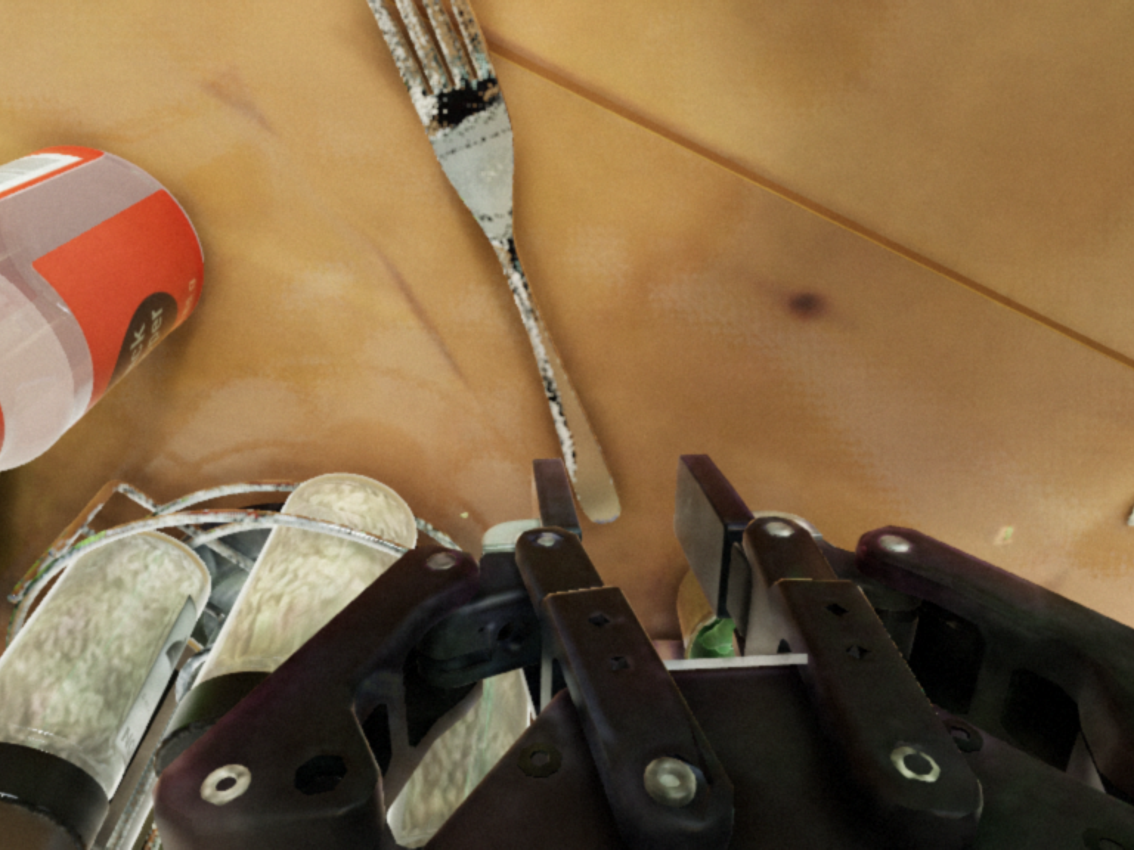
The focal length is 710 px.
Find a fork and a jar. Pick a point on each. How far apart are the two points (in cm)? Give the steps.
Fork: pixel (458, 123), depth ≈ 18.0 cm
Jar: pixel (99, 652), depth ≈ 19.7 cm
Gap in the image plane ≈ 17.2 cm
Depth gap = 19.7 − 18.0 = 1.7 cm
Total distance = √(gap in the image plane² + depth gap²) = √(17.2² + 1.7²) = 17.3 cm
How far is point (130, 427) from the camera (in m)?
0.233
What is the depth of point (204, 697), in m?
0.153
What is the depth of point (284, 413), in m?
0.229
